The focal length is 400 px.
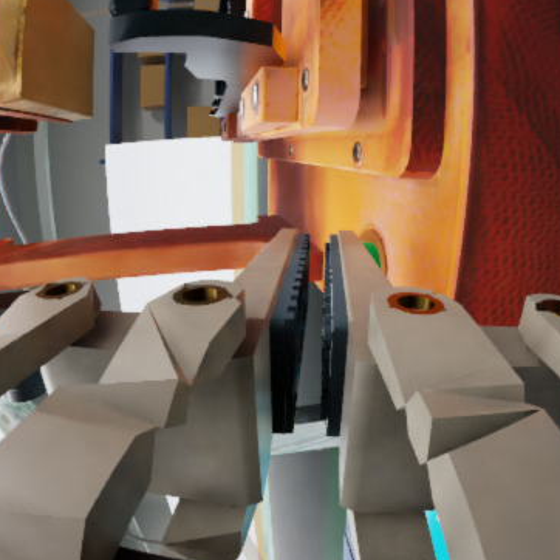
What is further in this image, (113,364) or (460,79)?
(460,79)

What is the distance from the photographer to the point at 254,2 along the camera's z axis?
0.350 ft

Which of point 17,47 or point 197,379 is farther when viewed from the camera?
point 17,47

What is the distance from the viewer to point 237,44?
76 millimetres

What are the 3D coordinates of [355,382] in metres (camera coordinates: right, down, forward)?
(0.007, 0.010, 0.038)

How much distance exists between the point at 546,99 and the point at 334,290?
0.242 feet

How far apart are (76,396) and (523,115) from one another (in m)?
0.098

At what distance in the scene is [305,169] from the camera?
208 mm

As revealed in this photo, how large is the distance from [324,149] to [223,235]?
0.096m

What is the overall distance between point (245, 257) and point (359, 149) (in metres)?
0.110

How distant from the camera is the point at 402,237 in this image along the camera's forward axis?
10.9cm

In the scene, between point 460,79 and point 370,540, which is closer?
point 370,540

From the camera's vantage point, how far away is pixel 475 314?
0.089m

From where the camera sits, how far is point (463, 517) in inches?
0.59

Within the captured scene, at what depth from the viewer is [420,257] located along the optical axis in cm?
10.1

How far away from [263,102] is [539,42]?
71 mm

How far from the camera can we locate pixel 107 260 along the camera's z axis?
194 millimetres

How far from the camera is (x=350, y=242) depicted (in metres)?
0.087

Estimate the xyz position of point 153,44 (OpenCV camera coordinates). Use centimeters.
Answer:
(-2.7, -4.9, 7.1)

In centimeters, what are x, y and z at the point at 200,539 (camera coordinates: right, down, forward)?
(-1.0, 3.1, 4.0)

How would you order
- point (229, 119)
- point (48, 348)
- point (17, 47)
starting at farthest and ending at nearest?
point (229, 119)
point (17, 47)
point (48, 348)

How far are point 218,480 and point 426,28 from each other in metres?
0.097

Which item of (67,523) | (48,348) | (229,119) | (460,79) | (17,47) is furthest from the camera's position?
(229,119)
